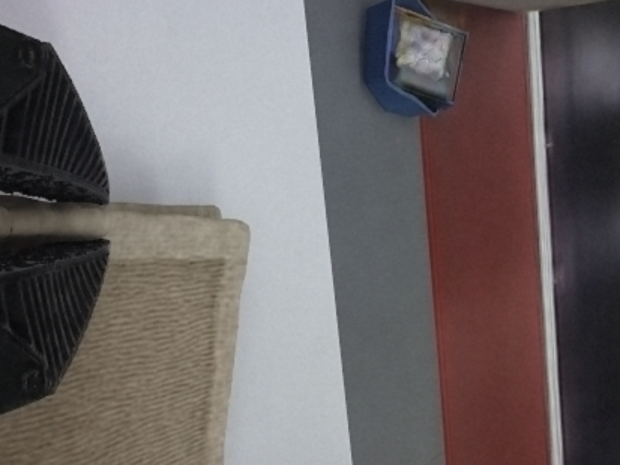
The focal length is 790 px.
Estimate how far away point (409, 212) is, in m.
2.043
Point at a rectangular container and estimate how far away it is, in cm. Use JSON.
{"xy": [431, 90], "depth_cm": 194.4}
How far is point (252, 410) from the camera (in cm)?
33.5
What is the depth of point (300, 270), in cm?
36.2
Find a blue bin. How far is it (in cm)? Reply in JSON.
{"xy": [376, 63], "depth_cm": 182.6}
